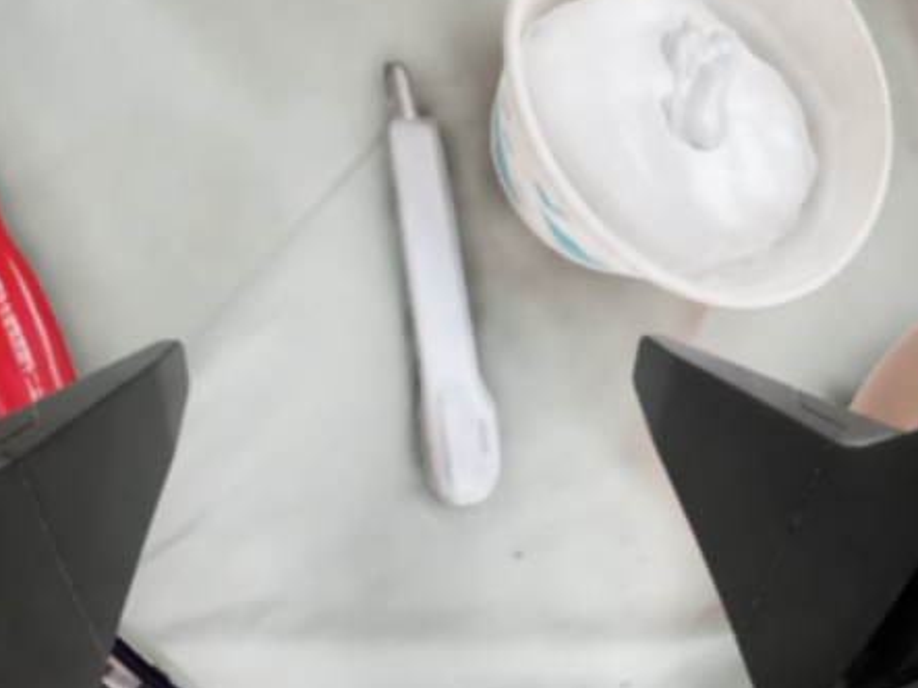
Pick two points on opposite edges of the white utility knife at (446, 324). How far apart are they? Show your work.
Physical size ≈ 12.7 cm
Opposite edges: (422, 118), (468, 503)
Size in pixels = √((468 − 422)² + (503 − 118)²) = 388 px
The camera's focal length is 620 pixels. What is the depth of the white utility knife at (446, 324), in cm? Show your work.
Distance = focal length × physical size ÷ size in pixels = 620 × 12.7 ÷ 388 = 20.3 cm
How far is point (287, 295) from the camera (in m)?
0.21
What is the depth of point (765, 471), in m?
0.07
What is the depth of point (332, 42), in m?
0.20
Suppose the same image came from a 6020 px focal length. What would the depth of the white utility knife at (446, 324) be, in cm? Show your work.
Distance = focal length × physical size ÷ size in pixels = 6020 × 12.7 ÷ 388 = 197.0 cm
